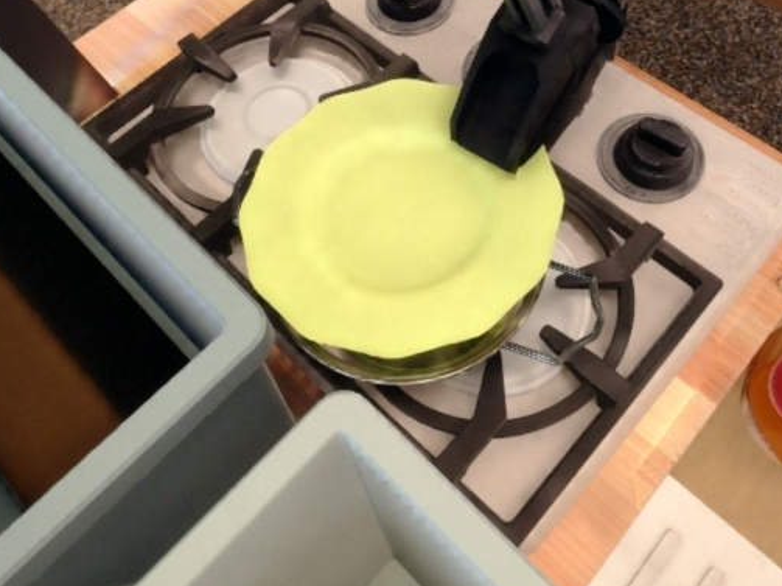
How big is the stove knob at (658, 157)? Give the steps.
Actual span: about 3.5 cm
Edges: (628, 127), (682, 181)
Span in pixels = sqrt((682 - 628)^2 + (181 - 127)^2) = 76 px
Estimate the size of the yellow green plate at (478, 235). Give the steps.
Actual span: about 7.8 cm
Edges: (291, 326), (466, 150)
Span in pixels = sqrt((466 - 291)^2 + (326 - 150)^2) = 248 px
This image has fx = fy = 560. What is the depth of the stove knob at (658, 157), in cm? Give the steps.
Depth = focal length * actual span / span in pixels = 560 * 3.5 / 76 = 25.8 cm
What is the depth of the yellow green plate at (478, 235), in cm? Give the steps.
Depth = focal length * actual span / span in pixels = 560 * 7.8 / 248 = 17.6 cm
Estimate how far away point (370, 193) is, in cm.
18.3
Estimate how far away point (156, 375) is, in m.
0.140
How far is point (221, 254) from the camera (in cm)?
24.7
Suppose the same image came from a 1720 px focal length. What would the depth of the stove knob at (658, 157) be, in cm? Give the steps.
Depth = focal length * actual span / span in pixels = 1720 * 3.5 / 76 = 79.2 cm
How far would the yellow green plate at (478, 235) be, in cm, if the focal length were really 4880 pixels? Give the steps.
Depth = focal length * actual span / span in pixels = 4880 * 7.8 / 248 = 153.5 cm
